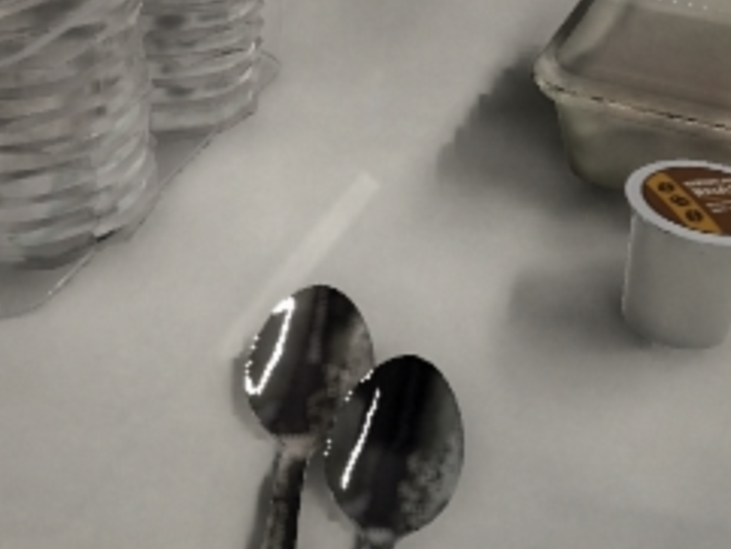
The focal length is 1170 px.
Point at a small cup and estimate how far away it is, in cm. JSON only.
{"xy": [677, 301], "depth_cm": 35.8}
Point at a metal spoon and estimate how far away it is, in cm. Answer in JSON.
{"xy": [326, 332], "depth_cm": 34.8}
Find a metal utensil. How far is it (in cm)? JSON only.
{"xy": [377, 441], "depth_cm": 31.8}
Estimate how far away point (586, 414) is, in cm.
34.2
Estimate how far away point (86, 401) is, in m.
0.331
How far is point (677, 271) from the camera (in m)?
0.351
